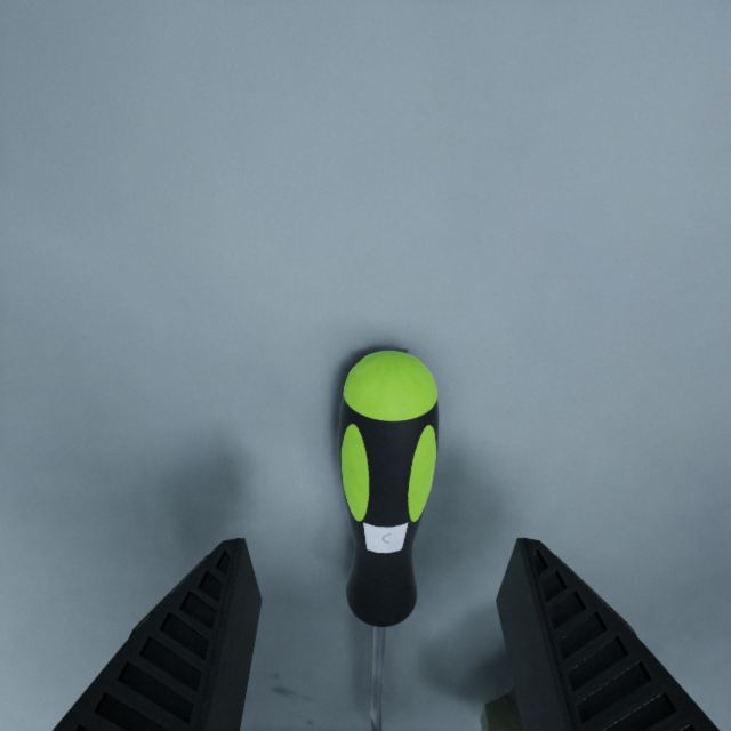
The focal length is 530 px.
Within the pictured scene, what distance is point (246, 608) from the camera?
0.11 m

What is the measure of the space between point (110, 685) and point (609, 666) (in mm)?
83

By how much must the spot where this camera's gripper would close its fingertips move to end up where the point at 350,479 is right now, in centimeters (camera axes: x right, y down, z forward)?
(-0.7, -1.3, 2.0)

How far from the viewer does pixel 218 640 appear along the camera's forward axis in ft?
0.30

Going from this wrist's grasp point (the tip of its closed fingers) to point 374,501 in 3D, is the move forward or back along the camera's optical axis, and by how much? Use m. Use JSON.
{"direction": "forward", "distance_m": 0.019}

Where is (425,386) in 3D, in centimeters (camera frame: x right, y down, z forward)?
(1.4, 0.5, 12.5)

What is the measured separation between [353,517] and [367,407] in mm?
40

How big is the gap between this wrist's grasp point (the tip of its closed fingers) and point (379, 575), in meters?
0.04

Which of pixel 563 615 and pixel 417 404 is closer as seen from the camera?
pixel 563 615

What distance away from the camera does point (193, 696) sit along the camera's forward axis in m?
0.09

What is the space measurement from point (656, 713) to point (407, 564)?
0.08 m

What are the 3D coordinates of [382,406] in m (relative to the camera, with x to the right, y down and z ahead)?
(0.004, 0.009, 0.122)

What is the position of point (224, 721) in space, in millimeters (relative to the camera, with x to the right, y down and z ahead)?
(-25, 62, 92)

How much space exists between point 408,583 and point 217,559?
0.08 metres

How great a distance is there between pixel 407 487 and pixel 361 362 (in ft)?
0.11

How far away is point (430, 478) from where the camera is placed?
0.454ft

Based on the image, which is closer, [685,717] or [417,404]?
[685,717]

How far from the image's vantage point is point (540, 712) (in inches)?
3.66

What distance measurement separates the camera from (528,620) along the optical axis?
0.326ft

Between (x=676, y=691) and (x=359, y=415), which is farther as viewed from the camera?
(x=359, y=415)

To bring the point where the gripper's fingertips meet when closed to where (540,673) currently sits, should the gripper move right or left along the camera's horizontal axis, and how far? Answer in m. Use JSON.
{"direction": "right", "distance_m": 0.028}

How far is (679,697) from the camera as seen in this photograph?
0.09 meters

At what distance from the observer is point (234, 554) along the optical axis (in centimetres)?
10.3

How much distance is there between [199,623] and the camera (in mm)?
93
